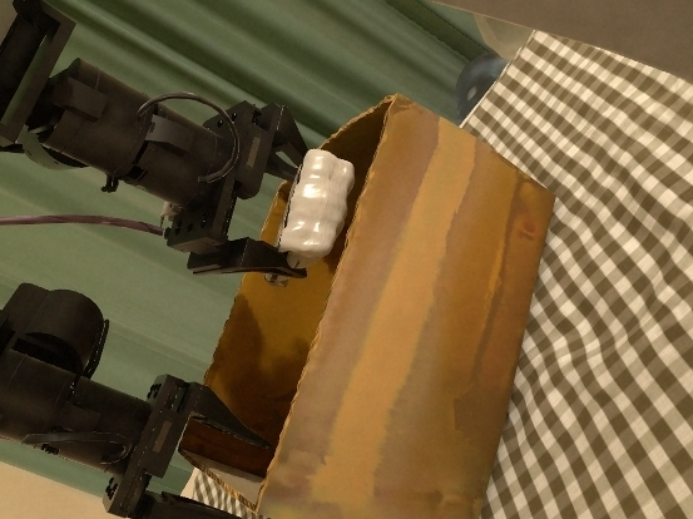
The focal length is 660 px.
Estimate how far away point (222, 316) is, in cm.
155.3
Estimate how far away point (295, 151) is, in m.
0.480
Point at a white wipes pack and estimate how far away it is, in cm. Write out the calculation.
Position in the image: (327, 213)
Opposite edges: (298, 268), (333, 155)
Apparent span = sqrt((333 - 298)^2 + (268 - 155)^2) = 118 px
Actual span: about 8.4 cm
Distance = focal length * actual span / apparent span = 660 * 8.4 / 118 = 47.0 cm
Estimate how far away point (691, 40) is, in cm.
11.2
